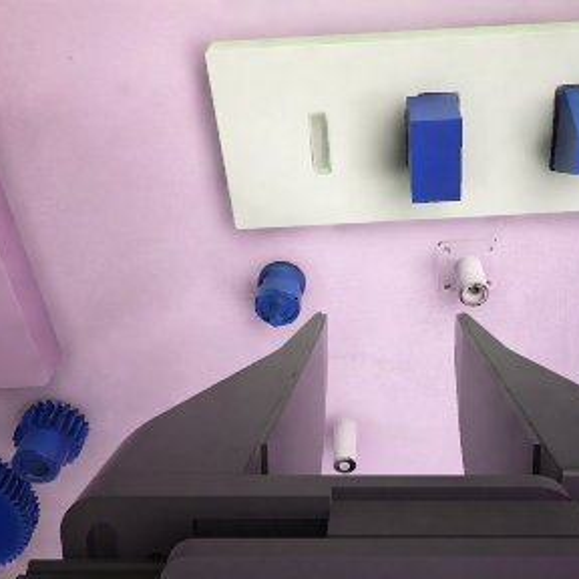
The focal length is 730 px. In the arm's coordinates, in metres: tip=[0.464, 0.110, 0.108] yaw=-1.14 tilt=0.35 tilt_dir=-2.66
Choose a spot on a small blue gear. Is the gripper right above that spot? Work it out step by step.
Small blue gear: pixel (43, 435)
Spot straight below the gripper: (385, 227)
Gap right in the picture ≈ -0.112 m
Gap up in the picture ≈ -0.069 m
Picture right, in the arm's axes = (cos(yaw), sin(yaw)) = (cos(-1.14), sin(-1.14)) = (0.418, -0.909)
Picture up, in the arm's axes = (-sin(yaw), cos(yaw)) = (0.909, 0.418)
Move = gap right × picture right + gap up × picture up = -0.112 × (0.418, -0.909) + (-0.069) × (0.909, 0.418) = (-0.110, 0.073) m
Target = tip + move = (0.464, 0.110) + (-0.110, 0.073) = (0.354, 0.183) m
Length of the move = √((-0.110)² + 0.073²) = 0.132 m
Lined up (within 0.02 m)? 0.132 ≥ 0.02, so no
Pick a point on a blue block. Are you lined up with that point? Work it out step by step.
Blue block: pixel (445, 131)
Spot straight below the gripper: (385, 227)
Gap right in the picture ≈ 0.013 m
Gap up in the picture ≈ 0.039 m
Picture right, in the arm's axes = (cos(yaw), sin(yaw)) = (cos(-1.14), sin(-1.14)) = (0.418, -0.909)
Picture up, in the arm's axes = (-sin(yaw), cos(yaw)) = (0.909, 0.418)
Move = gap right × picture right + gap up × picture up = 0.013 × (0.418, -0.909) + 0.039 × (0.909, 0.418) = (0.041, 0.004) m
Target = tip + move = (0.464, 0.110) + (0.041, 0.004) = (0.505, 0.114) m
Length of the move = √(0.041² + 0.004²) = 0.041 m
Lined up (within 0.02 m)? 0.041 ≥ 0.02, so no
